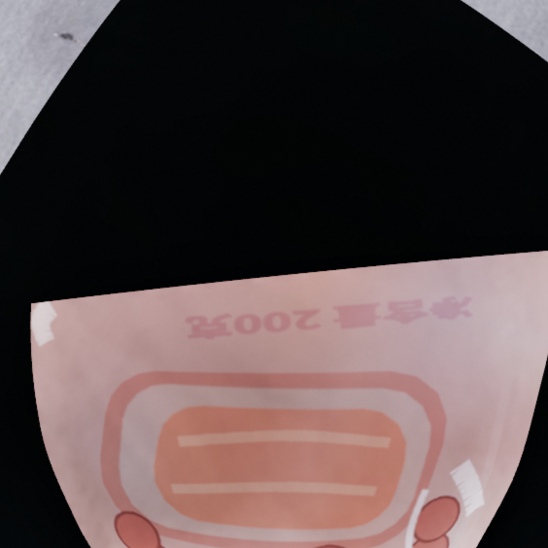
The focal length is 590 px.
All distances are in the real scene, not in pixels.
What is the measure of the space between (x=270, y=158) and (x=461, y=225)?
0.047 meters

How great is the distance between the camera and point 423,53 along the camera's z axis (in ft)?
0.438

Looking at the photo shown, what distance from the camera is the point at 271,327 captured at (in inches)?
4.02

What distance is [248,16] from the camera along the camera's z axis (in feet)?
0.444

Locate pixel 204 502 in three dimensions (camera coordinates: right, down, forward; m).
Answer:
(-0.013, 0.043, 0.105)

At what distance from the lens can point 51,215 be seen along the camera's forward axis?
13.7cm

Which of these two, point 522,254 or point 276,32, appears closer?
point 522,254

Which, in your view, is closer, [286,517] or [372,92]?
[286,517]

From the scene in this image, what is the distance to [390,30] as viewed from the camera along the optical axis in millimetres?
134

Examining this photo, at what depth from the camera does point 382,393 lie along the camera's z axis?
102mm

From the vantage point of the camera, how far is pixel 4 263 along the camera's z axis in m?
0.138

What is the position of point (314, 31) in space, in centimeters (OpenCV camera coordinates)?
(0.9, -5.9, 13.5)

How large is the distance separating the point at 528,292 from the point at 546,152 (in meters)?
0.048

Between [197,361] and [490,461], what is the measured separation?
0.210 feet

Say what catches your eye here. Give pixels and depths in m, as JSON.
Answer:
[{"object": "pink sauce pouch", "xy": [294, 533], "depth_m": 0.103}]

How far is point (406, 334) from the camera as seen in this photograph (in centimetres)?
10.2

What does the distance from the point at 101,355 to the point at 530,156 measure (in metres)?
0.107
